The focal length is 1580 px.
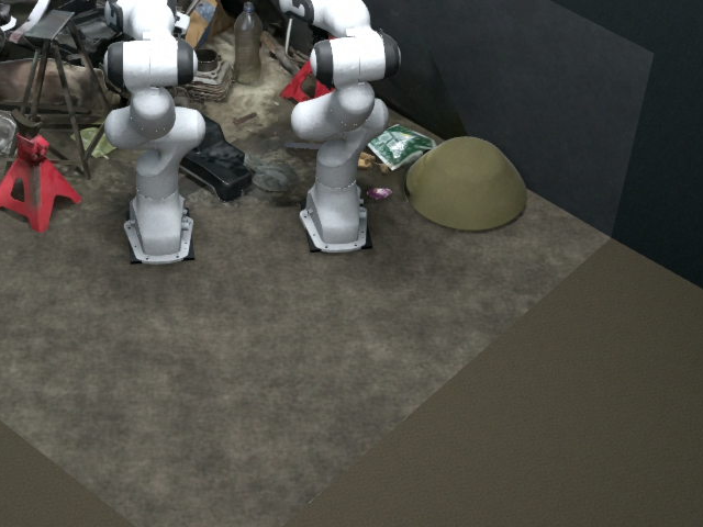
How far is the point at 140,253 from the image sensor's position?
13.693ft

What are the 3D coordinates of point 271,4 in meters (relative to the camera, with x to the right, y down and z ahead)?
(-0.241, -0.783, 4.771)

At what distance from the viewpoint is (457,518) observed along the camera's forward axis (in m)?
3.610

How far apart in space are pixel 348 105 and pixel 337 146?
350 millimetres

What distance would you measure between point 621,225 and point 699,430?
2.277ft

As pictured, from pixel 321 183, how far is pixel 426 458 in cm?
87.2

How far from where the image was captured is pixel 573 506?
3.656m

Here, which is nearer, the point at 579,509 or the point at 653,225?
the point at 579,509

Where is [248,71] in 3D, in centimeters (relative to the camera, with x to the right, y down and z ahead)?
(-30.7, -57.4, 471.6)

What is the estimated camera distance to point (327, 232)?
4.220m

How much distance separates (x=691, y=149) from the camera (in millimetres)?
4008

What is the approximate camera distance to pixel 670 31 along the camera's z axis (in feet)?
12.675

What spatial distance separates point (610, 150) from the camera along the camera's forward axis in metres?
4.196

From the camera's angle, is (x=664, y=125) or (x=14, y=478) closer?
(x=14, y=478)

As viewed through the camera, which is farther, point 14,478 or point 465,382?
point 465,382

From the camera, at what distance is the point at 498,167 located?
434.3cm

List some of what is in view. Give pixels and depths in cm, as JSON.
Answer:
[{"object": "metal frame stand", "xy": [49, 25], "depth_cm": 419.3}, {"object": "translucent plastic bottle", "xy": [253, 43], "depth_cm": 465.0}, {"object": "olive dome", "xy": [492, 183], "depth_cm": 432.3}]

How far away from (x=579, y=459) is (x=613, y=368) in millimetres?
327
